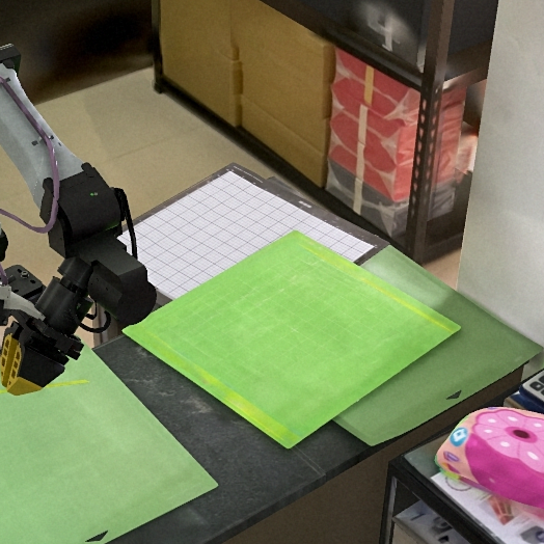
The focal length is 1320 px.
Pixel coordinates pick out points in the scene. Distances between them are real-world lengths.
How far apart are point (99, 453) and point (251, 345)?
11.50 inches

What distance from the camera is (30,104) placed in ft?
5.121

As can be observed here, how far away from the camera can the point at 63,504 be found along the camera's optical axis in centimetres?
162.1

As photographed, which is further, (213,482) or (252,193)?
(252,193)

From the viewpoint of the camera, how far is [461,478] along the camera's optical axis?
159.6 centimetres

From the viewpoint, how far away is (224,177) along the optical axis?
2209mm

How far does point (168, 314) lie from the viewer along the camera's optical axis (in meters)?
1.920

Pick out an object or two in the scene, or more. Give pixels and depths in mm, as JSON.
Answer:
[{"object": "colourful printed bag", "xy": [543, 478], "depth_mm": 1513}, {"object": "bright green cutting mat", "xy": [269, 321], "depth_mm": 1913}, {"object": "white grid cutting mat", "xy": [220, 206], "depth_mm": 2146}]

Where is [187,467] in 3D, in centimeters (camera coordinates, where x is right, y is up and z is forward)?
(-10.8, -25.0, 167.7)

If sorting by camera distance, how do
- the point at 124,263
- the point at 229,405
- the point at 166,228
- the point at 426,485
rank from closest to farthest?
the point at 124,263, the point at 426,485, the point at 229,405, the point at 166,228

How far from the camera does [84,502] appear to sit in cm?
162.3

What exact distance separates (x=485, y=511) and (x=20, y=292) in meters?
0.769

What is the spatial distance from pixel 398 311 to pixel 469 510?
442mm

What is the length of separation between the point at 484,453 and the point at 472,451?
0.015m

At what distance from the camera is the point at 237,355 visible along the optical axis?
184.8 cm

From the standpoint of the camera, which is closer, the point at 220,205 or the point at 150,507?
the point at 150,507

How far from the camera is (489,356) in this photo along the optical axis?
6.130 feet

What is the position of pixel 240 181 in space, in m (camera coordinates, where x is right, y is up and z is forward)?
(-0.053, 0.151, 2.201)
